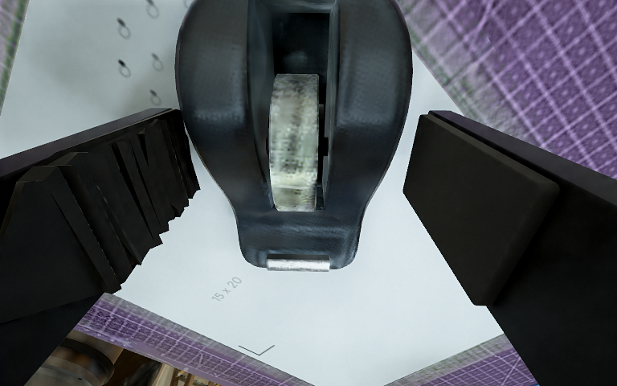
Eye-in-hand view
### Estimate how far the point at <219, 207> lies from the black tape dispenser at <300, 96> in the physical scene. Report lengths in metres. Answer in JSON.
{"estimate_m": 0.084}

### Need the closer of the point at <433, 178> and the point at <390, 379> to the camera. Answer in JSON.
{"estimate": "point at <433, 178>"}

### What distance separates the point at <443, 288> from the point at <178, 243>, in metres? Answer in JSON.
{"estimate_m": 0.159}

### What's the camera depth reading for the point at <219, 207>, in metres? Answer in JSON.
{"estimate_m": 0.124}

